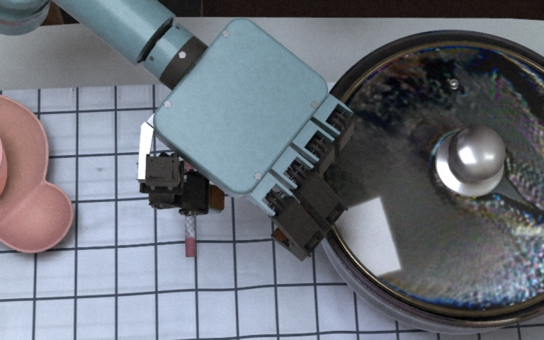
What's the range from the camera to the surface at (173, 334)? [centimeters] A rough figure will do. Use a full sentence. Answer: The distance from the camera to the surface at (173, 334) comes out to 97 centimeters.
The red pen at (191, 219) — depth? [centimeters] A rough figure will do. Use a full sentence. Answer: The distance between the lens and the red pen at (191, 219) is 100 centimeters.
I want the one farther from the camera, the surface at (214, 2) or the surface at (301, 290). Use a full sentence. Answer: Comparing the surface at (214, 2) with the surface at (301, 290), the object at greater depth is the surface at (214, 2).
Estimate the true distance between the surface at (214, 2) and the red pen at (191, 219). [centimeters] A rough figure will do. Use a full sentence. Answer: The actual distance between the surface at (214, 2) and the red pen at (191, 219) is close to 97 centimeters.
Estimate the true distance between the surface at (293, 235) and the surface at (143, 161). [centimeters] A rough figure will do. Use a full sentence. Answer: The estimated distance from the surface at (143, 161) to the surface at (293, 235) is 12 centimeters.
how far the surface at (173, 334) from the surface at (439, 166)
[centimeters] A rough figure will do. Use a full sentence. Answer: The surface at (173, 334) and the surface at (439, 166) are 29 centimeters apart.
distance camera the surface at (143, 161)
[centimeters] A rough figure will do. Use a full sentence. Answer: The surface at (143, 161) lies at roughly 75 centimeters from the camera.
